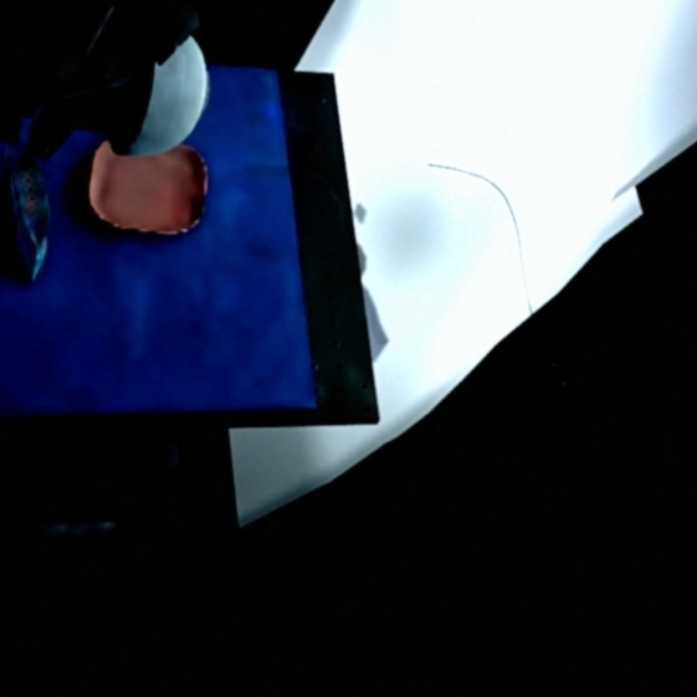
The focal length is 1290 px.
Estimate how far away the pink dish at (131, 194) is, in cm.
148.8
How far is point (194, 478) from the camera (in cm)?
187.0
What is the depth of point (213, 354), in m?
1.456
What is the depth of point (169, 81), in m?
1.238
